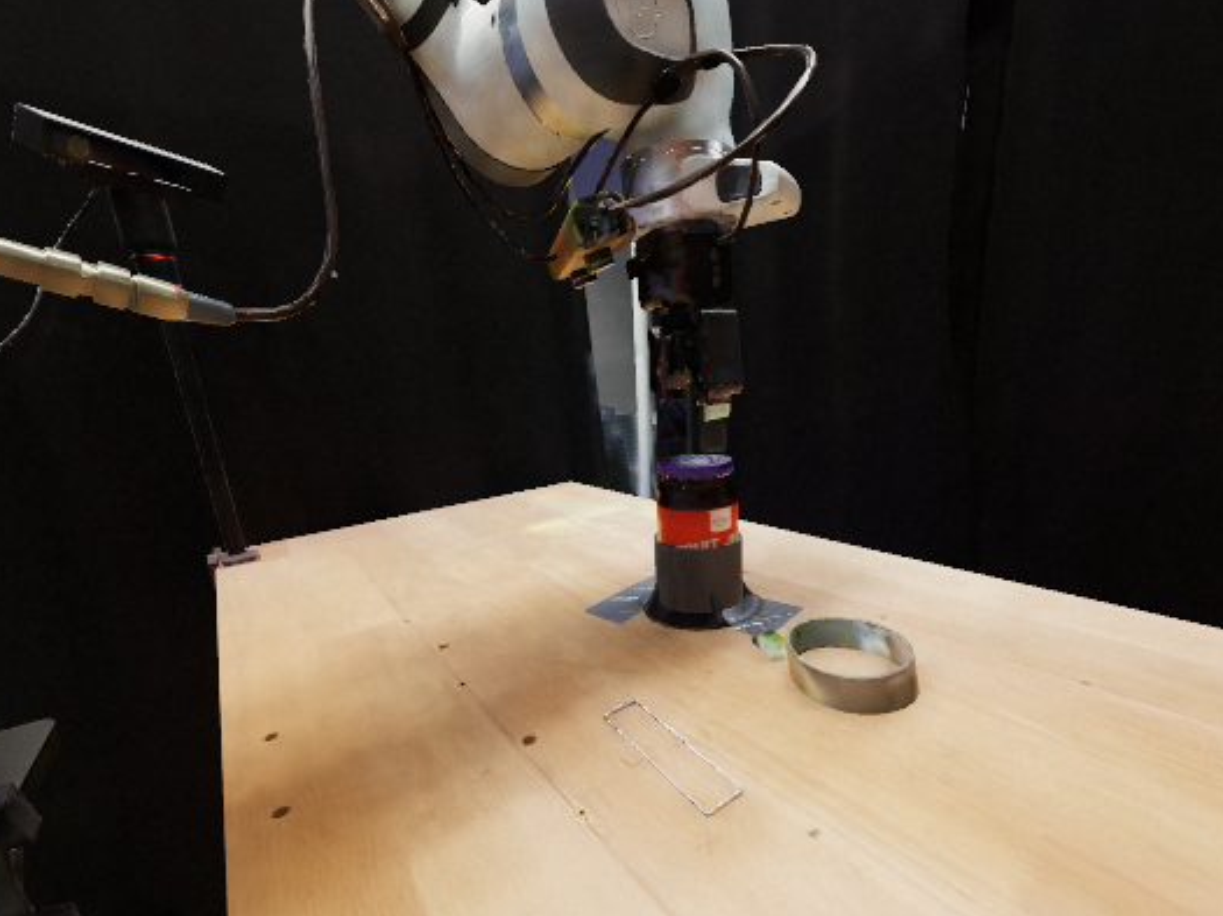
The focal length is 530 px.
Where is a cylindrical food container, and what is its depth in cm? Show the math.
Position in the image: (681, 518)
Edge pixels: (656, 510), (738, 510)
Size in the image = 738 - 656 = 82 px
True size ≈ 6.9 cm
Depth = focal length · true size / size in the image = 530 · 6.9 / 82 = 44.6 cm
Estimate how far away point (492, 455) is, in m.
1.04
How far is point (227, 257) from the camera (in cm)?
74.4
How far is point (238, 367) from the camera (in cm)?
76.9
